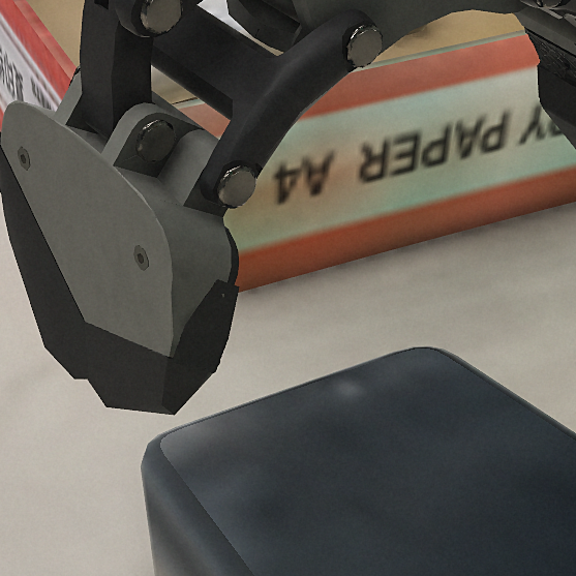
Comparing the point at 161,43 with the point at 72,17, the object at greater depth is the point at 72,17.
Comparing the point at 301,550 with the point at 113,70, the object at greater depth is the point at 301,550.
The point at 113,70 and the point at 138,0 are 1.5 centimeters apart.
